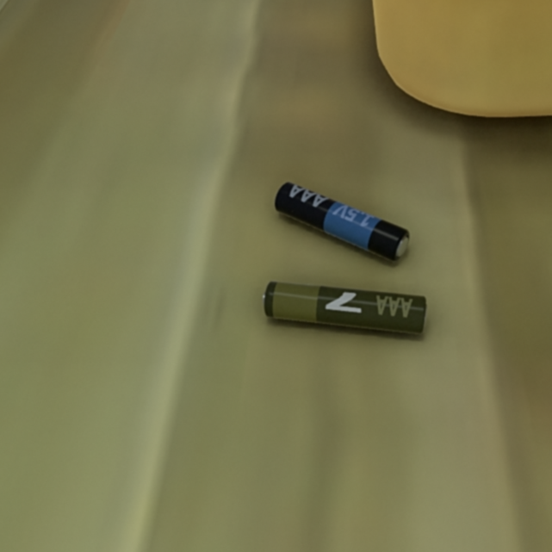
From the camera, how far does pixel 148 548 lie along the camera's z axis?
5.72 inches

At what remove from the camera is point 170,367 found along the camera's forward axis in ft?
0.58

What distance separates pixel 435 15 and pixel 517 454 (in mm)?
134

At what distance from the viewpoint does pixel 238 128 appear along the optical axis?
24.3 centimetres

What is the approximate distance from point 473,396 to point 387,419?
0.02 meters

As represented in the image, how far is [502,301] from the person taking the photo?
180mm

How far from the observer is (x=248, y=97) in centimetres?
25.6

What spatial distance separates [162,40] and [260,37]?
0.04 m

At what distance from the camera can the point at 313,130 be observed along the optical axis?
23.8cm

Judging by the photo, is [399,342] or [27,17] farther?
[27,17]

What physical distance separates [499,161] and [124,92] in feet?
0.50

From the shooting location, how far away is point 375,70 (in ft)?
0.85

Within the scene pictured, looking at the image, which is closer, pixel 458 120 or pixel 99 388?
pixel 99 388

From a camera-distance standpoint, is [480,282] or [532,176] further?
[532,176]

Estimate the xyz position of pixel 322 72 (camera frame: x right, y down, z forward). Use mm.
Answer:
(19, -83, 262)

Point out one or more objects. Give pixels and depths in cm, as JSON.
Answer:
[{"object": "small dark battery", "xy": [288, 301], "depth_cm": 17.6}]

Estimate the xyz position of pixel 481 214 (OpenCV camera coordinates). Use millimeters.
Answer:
(65, -19, 202)

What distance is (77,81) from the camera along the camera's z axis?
0.906 feet
